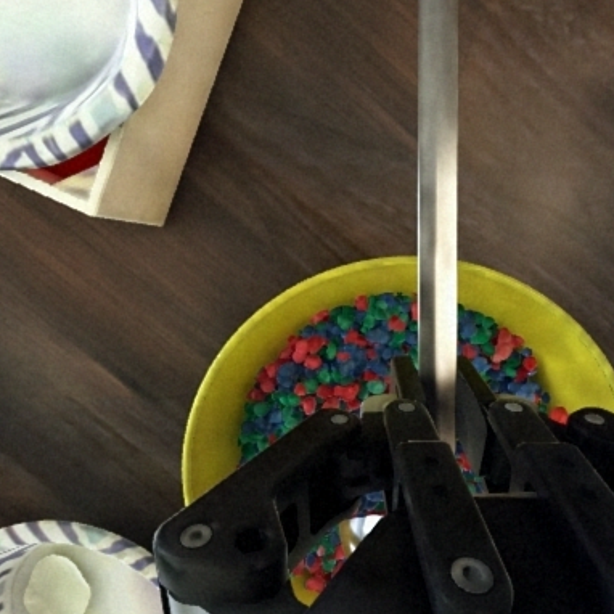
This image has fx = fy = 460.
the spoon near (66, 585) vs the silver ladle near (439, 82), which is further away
the spoon
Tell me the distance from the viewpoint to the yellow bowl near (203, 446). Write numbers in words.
one hundred eighty-six millimetres
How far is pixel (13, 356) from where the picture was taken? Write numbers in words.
two hundred fifty-five millimetres
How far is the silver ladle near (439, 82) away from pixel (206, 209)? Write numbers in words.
one hundred thirty millimetres
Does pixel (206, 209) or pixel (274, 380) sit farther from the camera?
pixel (206, 209)
